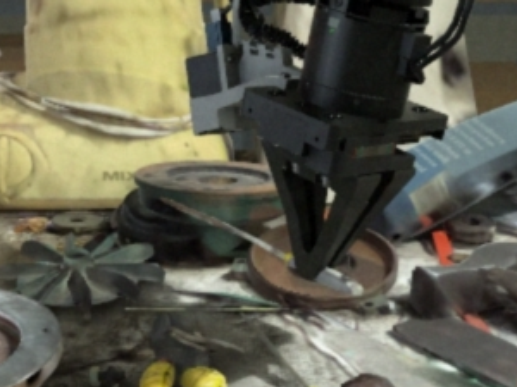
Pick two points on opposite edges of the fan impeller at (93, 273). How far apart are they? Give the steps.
Physical size ≈ 9.4 cm
Edge pixels: (17, 286), (154, 263)
Size in pixels = √((154 − 17)² + (286 − 263)²) = 139 px
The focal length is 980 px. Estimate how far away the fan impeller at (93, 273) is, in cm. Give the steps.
Depth = focal length × physical size / size in pixels = 980 × 9.4 / 139 = 66.3 cm
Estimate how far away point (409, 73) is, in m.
0.486
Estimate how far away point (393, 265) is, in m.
0.688
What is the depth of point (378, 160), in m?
0.496
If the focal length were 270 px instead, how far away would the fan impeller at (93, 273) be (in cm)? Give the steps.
Depth = focal length × physical size / size in pixels = 270 × 9.4 / 139 = 18.3 cm
